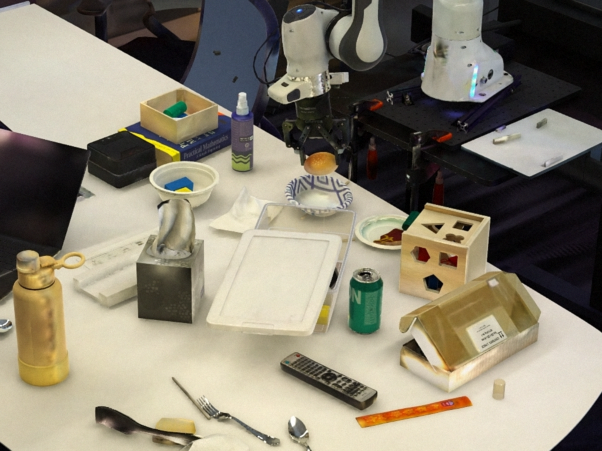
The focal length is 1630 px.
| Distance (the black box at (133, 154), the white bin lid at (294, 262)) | 0.66 meters |
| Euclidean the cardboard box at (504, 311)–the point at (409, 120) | 0.69 meters |
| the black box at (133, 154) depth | 3.68 meters |
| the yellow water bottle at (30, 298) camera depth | 2.92 meters |
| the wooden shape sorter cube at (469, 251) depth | 3.22 meters |
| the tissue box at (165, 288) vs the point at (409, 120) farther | The point at (409, 120) |
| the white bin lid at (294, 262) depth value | 3.18 meters |
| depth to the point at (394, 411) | 2.96 meters |
